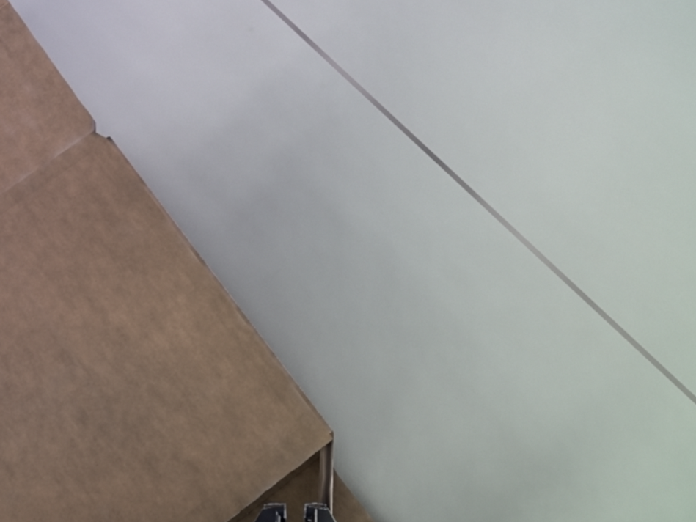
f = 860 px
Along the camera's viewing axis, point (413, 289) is 208 mm out.
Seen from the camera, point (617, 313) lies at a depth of 208 mm.
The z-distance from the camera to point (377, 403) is 201 mm.
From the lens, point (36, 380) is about 131 mm away.
